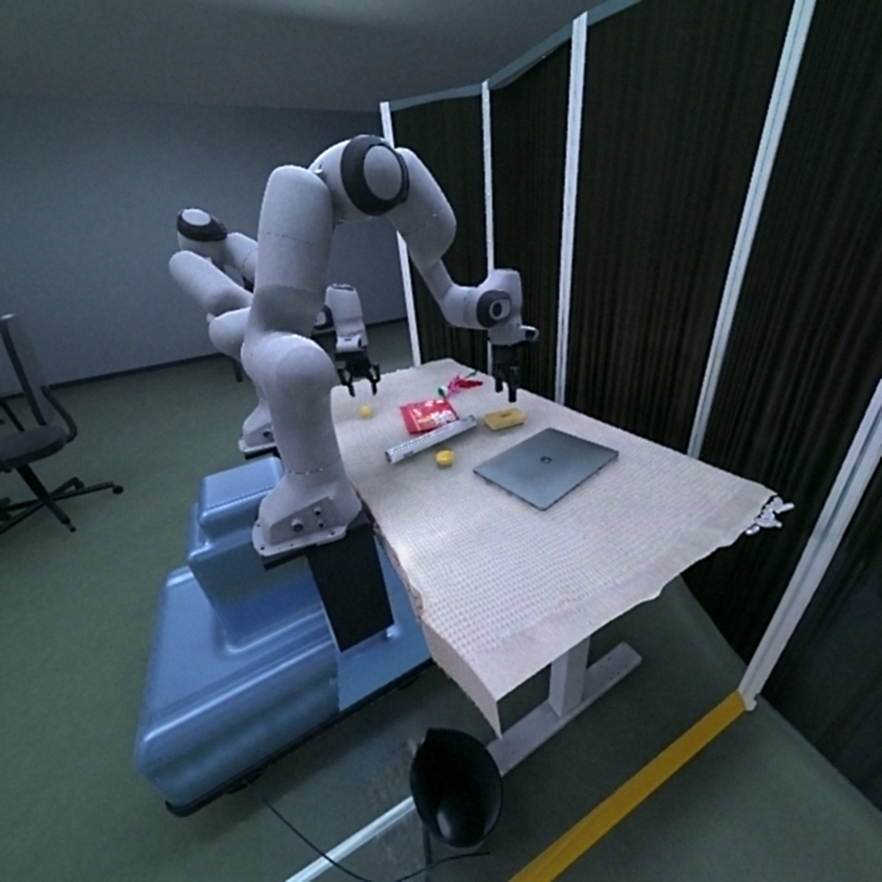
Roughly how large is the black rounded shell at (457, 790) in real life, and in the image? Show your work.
Real size: about 20.9 cm
Edges: (410, 767), (501, 812)
Apparent size = sqrt((501 - 410)^2 + (812 - 767)^2) = 102 px
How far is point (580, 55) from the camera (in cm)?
106.5
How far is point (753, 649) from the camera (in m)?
1.01
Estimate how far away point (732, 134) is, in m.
0.92
